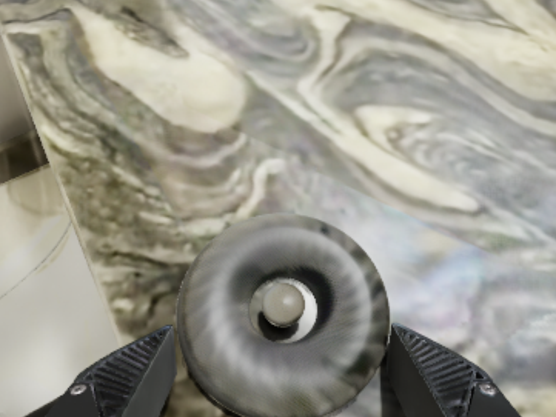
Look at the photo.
**Question:** What distance separates the surface at (57, 96) from the camera in cm? Reply in plain English.
**Answer:** Its depth is about 26.7 cm.

**Question:** What distance separates the surface at (350, 34) from the camera in cm? Reply in plain English.
**Answer:** The surface at (350, 34) sits about 29.4 cm away.

**Question:** Estimate depth: the surface at (168, 370). Use cm. Reply in plain English.
**Answer:** 16.8 cm.

**Question:** For this image, is the surface at (97, 122) less than 10 cm away from the camera? Write 1 for yes and 0 for no.
**Answer:** 0

**Question:** The surface at (453, 382) and the surface at (168, 370): distance in cm? Reply in plain English.
**Answer:** Approximately 11.6 cm.

**Question:** What is the true 3D distance from the surface at (57, 96) to the surface at (481, 180) in cm? Reply in plain English.
**Answer:** They're about 27.0 cm apart.

**Question:** Estimate the distance between the camera and the surface at (453, 30). Use cm. Reply in plain English.
**Answer:** It's about 29.7 cm away.

**Question:** Estimate how far from the lens the surface at (481, 180) is. Use cm. Reply in plain English.
**Answer:** 23.6 cm.

